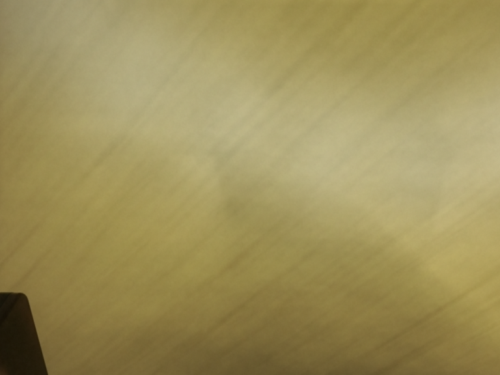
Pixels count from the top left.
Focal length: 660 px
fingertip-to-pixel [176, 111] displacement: Left by 22 millimeters / up by 23 millimeters / forward by 24 millimeters
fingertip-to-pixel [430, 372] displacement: Right by 27 millimeters / down by 44 millimeters / forward by 32 millimeters
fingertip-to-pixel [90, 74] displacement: Left by 36 millimeters / up by 30 millimeters / forward by 24 millimeters
